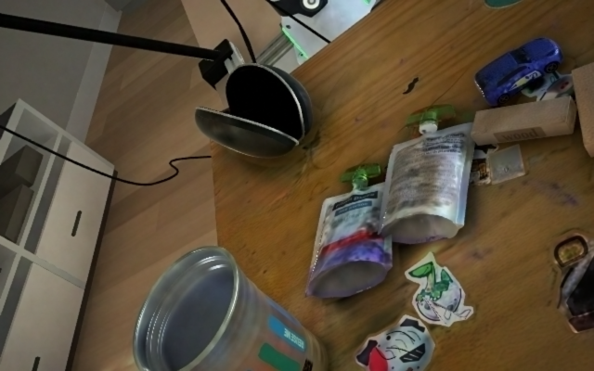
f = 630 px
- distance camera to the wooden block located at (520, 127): 476 mm.
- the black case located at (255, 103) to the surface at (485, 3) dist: 292 mm.
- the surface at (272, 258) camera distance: 597 mm.
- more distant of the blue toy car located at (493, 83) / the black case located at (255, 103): The black case.
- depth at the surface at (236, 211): 678 mm.
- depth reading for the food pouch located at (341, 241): 512 mm.
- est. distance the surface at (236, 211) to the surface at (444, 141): 254 mm.
